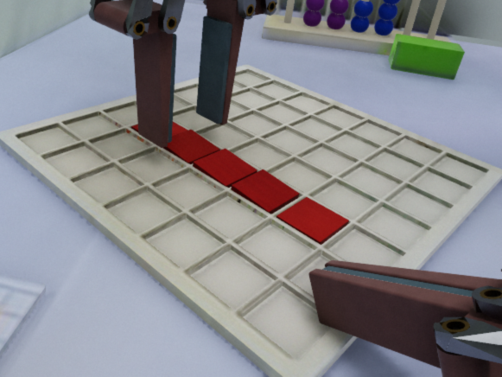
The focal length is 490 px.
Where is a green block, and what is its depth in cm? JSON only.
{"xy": [446, 66], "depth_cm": 45.3}
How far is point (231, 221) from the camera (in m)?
0.234
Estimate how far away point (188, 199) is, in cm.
24.6
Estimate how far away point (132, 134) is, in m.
0.297
